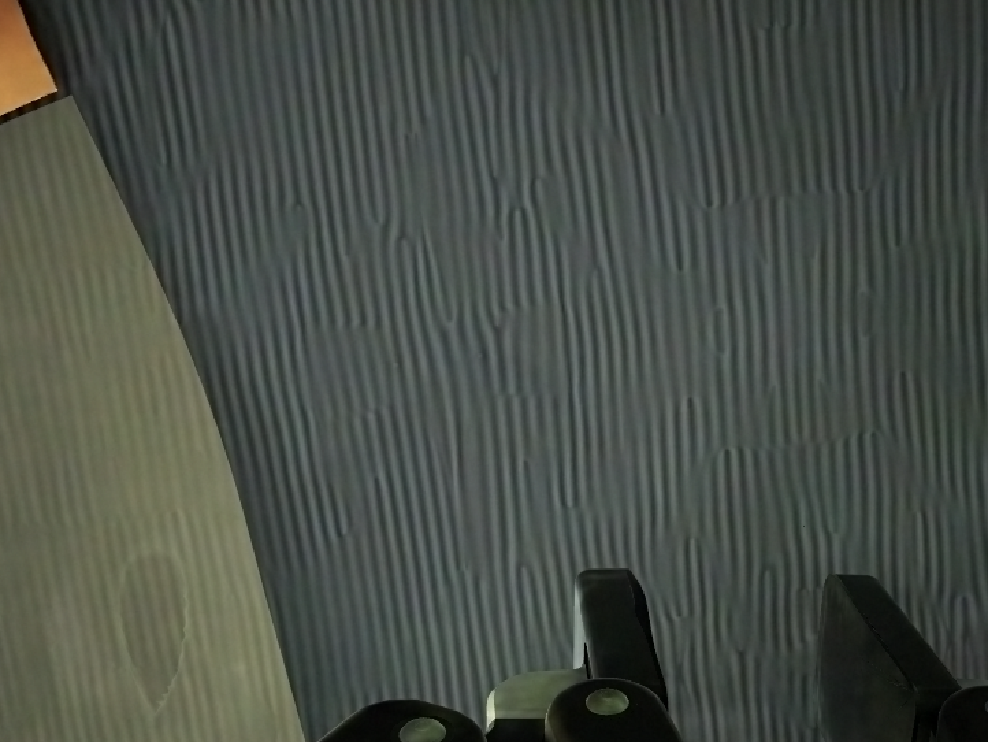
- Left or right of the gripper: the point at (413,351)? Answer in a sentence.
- Relative to the gripper, the point at (413,351) is on the left.
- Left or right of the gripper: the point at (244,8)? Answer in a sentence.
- Relative to the gripper, the point at (244,8) is on the left.
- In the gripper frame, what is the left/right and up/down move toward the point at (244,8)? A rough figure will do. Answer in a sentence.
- To center the point at (244,8) on the tool axis, the gripper moves 8cm left and 9cm up.
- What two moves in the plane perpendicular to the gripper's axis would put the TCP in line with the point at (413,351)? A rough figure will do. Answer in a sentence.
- The sideways and vertical offset from the gripper's axis to the point at (413,351) is 5cm left and 2cm up.
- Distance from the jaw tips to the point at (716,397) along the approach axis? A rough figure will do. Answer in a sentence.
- Only counting the approach direction, the point at (716,397) is forward of the fingertip plane by 9cm.
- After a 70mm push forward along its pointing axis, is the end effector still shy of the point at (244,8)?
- Yes.
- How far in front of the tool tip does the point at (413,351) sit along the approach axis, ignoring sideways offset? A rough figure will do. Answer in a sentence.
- To be level with the point at (413,351), the gripper must still advance 8cm.
